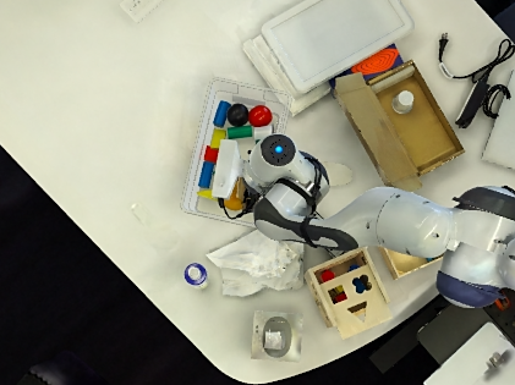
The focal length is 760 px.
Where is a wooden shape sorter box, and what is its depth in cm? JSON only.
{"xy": [360, 306], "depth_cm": 182.4}
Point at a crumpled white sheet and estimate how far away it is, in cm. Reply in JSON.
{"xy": [270, 264], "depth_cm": 179.2}
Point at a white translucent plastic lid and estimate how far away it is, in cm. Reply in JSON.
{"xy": [343, 37], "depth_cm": 185.7}
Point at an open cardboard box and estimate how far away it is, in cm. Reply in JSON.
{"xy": [390, 131], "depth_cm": 182.1}
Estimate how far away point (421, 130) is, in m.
1.869
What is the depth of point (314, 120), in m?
1.888
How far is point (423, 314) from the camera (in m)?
2.477
